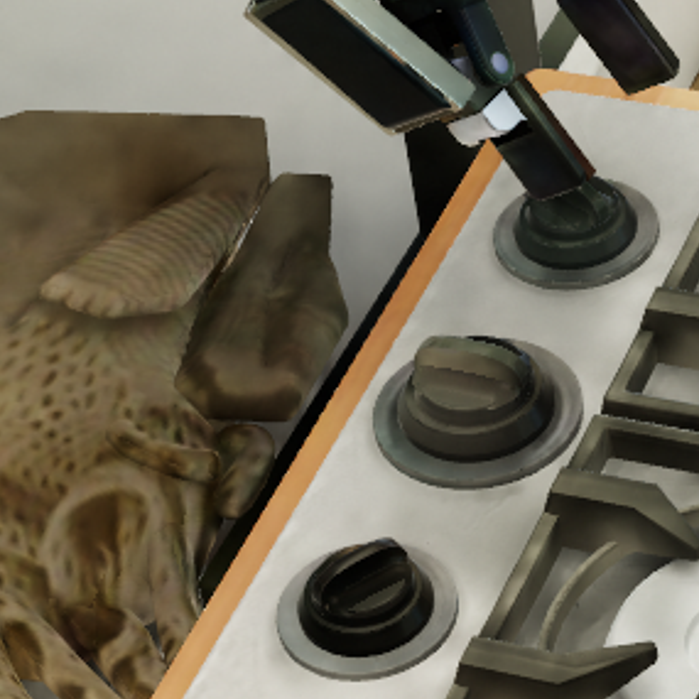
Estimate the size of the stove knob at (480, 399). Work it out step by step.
Physical size ~ 4.3 cm
Edge pixels: (399, 399), (556, 399)
Size in pixels = 556 - 399 = 157 px
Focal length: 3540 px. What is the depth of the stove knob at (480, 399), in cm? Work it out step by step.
Depth = focal length * physical size / size in pixels = 3540 * 4.3 / 157 = 97.0 cm
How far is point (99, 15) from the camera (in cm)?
217.3
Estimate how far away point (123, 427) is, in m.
1.757
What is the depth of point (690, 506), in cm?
94.6
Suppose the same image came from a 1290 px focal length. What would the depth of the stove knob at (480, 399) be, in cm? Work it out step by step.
Depth = focal length * physical size / size in pixels = 1290 * 4.3 / 157 = 35.3 cm
